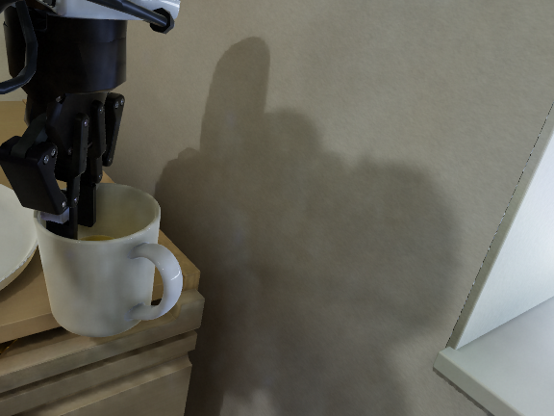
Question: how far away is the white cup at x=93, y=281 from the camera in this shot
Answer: Looks like 37.3 cm.

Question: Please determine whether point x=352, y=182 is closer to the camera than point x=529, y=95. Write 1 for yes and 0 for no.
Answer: 0

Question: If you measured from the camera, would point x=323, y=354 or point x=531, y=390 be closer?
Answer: Point x=531, y=390 is closer to the camera.

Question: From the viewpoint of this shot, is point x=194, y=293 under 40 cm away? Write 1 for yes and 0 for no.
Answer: 0

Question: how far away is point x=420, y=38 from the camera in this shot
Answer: Close to 41.2 cm.

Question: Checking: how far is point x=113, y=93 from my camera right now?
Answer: Point x=113, y=93 sits about 40.9 cm away.

